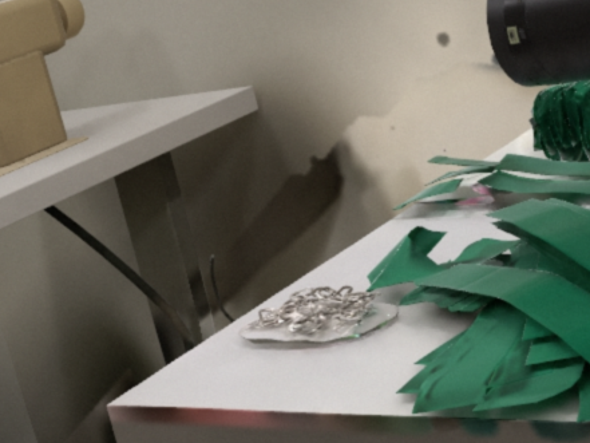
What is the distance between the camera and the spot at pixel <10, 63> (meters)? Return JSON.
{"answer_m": 2.02}
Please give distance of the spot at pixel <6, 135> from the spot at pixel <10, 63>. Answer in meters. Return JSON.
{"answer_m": 0.10}
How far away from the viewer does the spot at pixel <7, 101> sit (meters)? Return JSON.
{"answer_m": 2.02}
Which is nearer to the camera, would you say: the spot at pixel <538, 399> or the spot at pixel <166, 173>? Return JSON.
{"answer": "spot at pixel <538, 399>"}
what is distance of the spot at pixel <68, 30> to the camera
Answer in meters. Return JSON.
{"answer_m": 2.14}
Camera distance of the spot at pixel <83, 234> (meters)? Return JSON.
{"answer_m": 2.01}
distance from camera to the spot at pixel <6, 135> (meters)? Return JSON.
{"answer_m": 2.01}
